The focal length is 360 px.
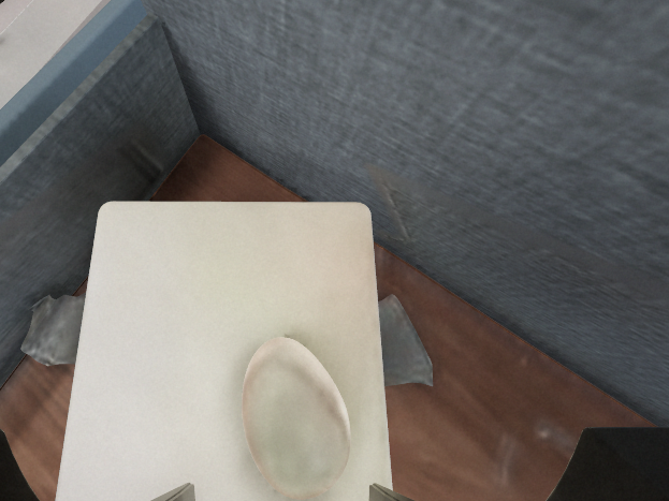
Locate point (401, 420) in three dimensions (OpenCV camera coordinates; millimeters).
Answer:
(37, 112, 280)

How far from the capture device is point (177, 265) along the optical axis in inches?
6.79

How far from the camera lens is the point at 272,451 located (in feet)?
0.450

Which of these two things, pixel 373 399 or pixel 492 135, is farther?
pixel 373 399

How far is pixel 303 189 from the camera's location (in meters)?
0.307

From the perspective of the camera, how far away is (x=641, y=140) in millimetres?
121

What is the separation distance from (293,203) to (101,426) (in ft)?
0.457

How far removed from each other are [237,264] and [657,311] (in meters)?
0.193

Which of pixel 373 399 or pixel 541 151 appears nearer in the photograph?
pixel 541 151

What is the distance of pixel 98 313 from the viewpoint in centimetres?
16.2

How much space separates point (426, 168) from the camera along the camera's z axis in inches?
7.35

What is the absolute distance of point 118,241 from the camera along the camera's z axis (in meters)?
0.169

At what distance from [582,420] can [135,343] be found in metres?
0.297

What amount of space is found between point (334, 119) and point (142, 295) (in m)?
0.135

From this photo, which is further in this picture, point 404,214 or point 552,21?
point 404,214

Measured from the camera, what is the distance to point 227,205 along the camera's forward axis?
0.597 feet

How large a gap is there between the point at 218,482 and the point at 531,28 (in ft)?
0.656

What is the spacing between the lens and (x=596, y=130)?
0.124 m

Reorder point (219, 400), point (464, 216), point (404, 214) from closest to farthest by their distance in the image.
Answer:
point (219, 400), point (464, 216), point (404, 214)

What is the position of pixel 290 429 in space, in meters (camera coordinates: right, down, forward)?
(-0.019, 0.062, 0.137)

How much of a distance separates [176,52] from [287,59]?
3.92 inches

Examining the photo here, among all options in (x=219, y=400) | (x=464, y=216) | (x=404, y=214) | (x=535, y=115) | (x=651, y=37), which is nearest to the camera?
(x=651, y=37)

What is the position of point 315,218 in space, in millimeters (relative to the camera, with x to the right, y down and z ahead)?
(-14, -19, 189)
